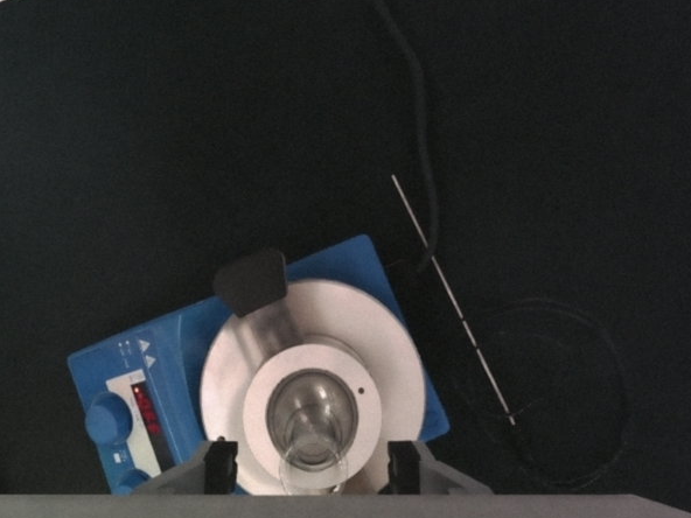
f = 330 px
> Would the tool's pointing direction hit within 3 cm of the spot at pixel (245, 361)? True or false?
false
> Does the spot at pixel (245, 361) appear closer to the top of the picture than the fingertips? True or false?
true
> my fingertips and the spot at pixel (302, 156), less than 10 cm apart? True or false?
false
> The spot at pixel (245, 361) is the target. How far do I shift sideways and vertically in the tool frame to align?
left: 4.3 cm / up: 1.9 cm
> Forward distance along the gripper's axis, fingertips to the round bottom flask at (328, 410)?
1.9 cm
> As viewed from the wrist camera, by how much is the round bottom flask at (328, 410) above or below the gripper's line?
up: 1.1 cm
